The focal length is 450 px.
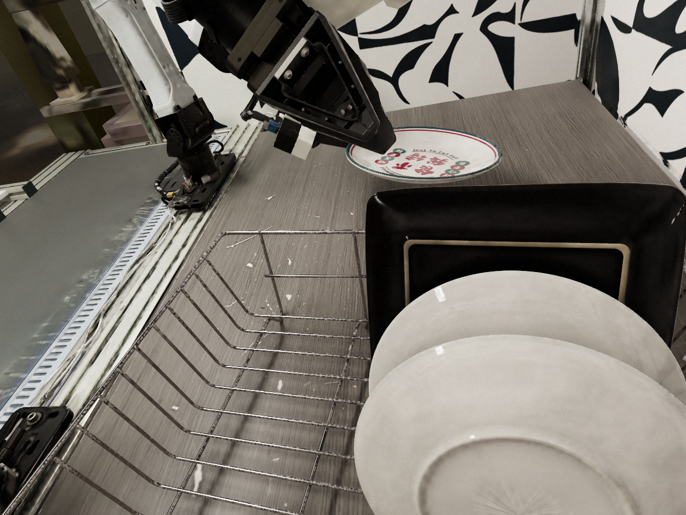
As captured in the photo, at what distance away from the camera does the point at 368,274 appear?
34.7 cm

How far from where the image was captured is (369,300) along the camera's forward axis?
1.158ft

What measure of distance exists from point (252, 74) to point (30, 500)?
443 millimetres

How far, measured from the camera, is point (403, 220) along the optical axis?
0.316 metres

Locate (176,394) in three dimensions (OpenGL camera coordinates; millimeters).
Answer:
(-185, -151, -496)

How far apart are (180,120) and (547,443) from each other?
73.0 cm

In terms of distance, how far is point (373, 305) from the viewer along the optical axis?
350 millimetres

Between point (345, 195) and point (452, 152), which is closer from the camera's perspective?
point (452, 152)

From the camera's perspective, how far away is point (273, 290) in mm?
602

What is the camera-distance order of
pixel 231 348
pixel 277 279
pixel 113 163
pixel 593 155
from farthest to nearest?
pixel 113 163 > pixel 593 155 > pixel 277 279 > pixel 231 348

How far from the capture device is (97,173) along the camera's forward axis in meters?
1.068

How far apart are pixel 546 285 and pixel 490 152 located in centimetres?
36.6

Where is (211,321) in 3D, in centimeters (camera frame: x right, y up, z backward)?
(-16.9, -8.2, -57.9)

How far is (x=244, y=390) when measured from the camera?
44.7cm

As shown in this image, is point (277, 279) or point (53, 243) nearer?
point (277, 279)

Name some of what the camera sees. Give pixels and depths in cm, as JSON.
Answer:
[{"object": "metal wire dish rack", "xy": [61, 442], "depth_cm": 32.9}, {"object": "white plate", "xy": [417, 145], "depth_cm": 65.5}]

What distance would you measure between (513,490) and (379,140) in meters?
0.241

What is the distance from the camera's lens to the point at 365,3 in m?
0.328
